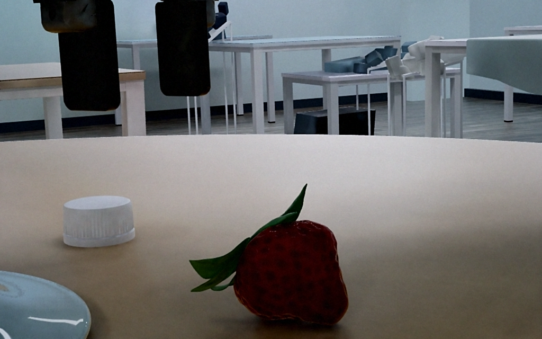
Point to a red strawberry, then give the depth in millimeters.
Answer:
(294, 264), 256 millimeters

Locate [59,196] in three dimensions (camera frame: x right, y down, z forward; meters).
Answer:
(-0.119, 0.015, 0.486)

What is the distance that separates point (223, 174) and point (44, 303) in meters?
0.271

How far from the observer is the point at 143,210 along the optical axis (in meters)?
0.440

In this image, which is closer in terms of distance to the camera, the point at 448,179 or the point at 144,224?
the point at 144,224

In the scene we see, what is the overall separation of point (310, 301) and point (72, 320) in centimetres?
7.3

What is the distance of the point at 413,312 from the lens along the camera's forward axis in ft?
0.897

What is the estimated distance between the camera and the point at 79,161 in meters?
0.611

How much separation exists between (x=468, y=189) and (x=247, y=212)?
126mm

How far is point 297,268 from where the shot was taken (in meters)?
0.256

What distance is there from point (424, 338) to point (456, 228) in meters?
0.138

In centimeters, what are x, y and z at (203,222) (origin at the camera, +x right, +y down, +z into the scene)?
(-3.2, 2.5, 40.8)

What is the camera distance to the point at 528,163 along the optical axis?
54.2 cm

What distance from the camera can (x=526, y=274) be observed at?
31.0cm

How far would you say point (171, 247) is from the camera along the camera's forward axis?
0.365m

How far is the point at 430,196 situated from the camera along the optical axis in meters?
0.451

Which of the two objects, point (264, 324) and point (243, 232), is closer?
point (264, 324)

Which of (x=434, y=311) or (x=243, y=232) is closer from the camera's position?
(x=434, y=311)
